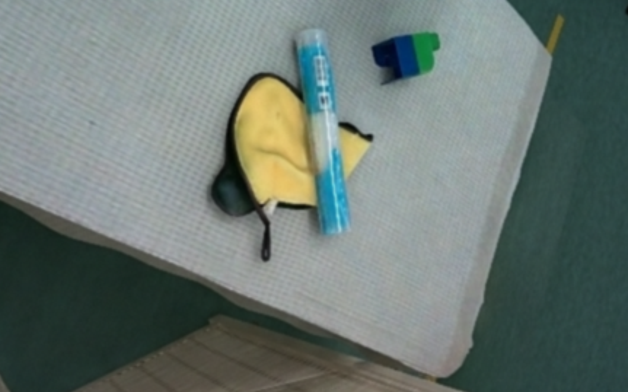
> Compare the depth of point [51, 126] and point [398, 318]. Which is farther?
Point [398, 318] is the more distant one.
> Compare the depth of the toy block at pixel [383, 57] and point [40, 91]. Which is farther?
The toy block at pixel [383, 57] is the more distant one.
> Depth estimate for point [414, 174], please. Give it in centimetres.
About 102.2 centimeters.
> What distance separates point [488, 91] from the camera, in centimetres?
112.6 centimeters.
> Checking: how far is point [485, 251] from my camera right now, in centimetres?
I'd estimate 110.7 centimeters.
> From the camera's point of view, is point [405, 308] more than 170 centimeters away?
no
